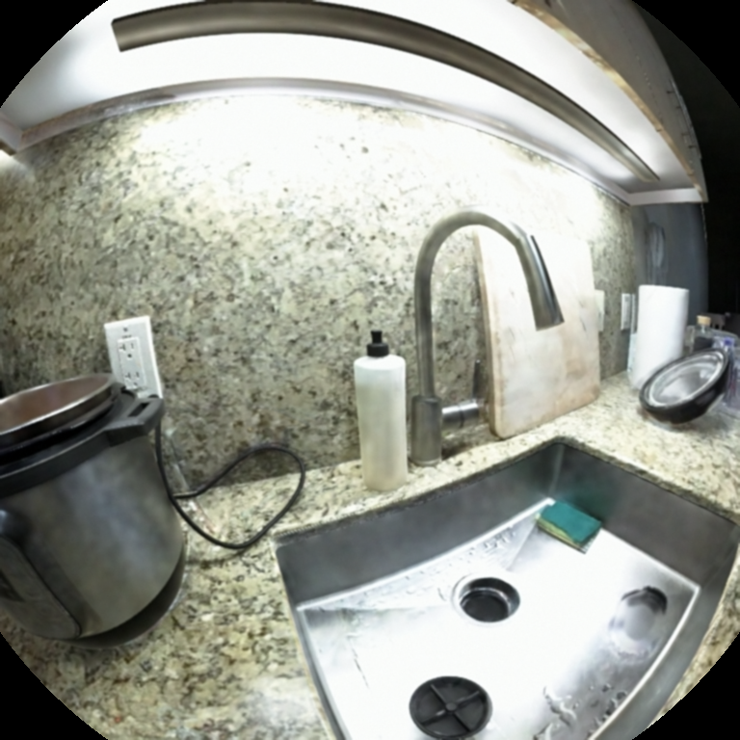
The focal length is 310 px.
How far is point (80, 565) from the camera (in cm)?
11.8
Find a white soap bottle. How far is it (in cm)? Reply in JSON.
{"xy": [378, 380], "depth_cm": 35.8}
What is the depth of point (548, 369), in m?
0.537
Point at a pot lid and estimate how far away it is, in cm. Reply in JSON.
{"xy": [666, 402], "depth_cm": 44.8}
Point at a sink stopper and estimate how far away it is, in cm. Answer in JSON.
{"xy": [458, 696], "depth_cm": 19.8}
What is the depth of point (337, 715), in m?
0.187
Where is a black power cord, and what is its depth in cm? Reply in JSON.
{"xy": [157, 449], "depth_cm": 25.9}
